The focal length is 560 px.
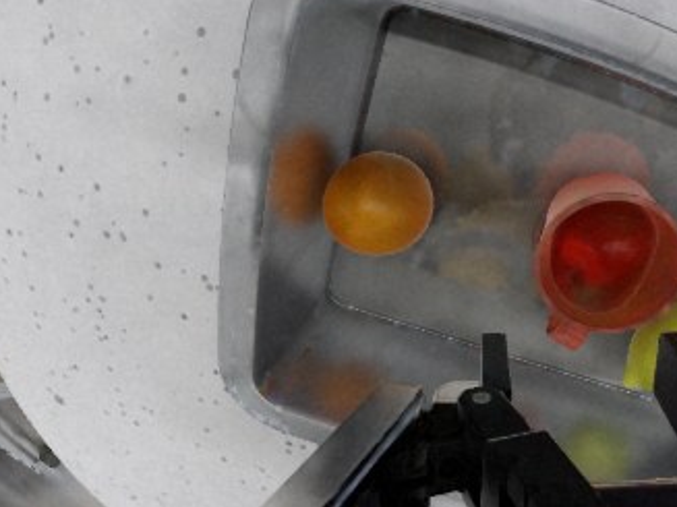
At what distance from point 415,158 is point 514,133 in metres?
0.04

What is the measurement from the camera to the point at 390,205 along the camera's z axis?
0.658 ft

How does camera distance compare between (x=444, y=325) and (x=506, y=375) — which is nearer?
(x=506, y=375)

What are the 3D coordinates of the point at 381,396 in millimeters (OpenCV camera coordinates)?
(9, 30, 113)

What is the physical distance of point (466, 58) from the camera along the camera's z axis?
200 mm

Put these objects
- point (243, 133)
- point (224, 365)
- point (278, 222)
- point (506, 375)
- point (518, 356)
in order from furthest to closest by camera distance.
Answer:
point (518, 356) → point (224, 365) → point (278, 222) → point (243, 133) → point (506, 375)

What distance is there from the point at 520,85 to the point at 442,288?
98mm

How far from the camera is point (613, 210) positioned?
0.17 m

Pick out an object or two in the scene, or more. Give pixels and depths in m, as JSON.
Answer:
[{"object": "red fruit", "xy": [613, 253], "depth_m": 0.165}, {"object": "orange fruit", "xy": [375, 187], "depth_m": 0.200}]

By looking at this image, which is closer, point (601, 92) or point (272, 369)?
point (601, 92)

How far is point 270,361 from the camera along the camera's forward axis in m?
0.23

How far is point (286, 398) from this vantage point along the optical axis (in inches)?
8.82

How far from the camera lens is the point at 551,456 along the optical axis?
84 mm

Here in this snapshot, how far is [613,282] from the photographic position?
0.554 ft

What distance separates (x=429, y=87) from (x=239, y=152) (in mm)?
83

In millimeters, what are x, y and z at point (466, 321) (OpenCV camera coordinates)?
(59, 32, 253)

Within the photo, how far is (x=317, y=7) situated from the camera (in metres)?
0.15

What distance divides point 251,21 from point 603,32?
0.315 ft
